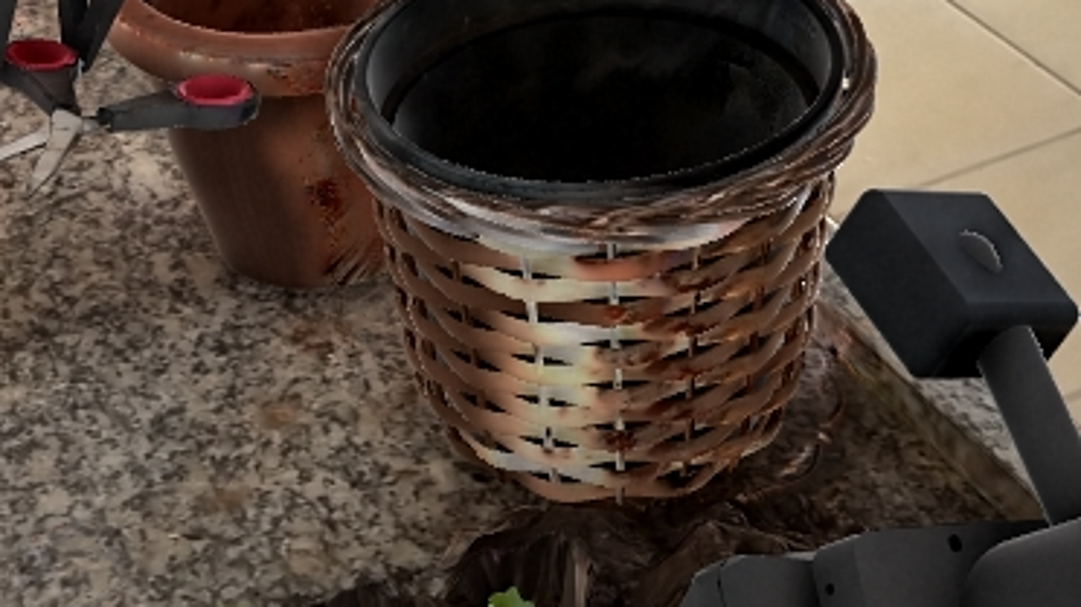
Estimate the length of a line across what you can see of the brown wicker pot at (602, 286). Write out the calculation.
Actual span ≈ 18.8 cm
Opposite edges: (395, 284), (863, 129)
Span in pixels = √((863 - 395)² + (284 - 129)²) = 493 px
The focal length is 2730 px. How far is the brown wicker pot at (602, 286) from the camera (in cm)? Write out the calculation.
Distance = focal length · actual span / span in pixels = 2730 · 18.8 / 493 = 104.1 cm
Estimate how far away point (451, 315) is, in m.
1.065
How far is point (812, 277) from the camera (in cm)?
108.4
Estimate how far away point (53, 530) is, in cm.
109.6
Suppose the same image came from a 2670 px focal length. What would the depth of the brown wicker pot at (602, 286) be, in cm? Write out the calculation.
Distance = focal length · actual span / span in pixels = 2670 · 18.8 / 493 = 101.8 cm
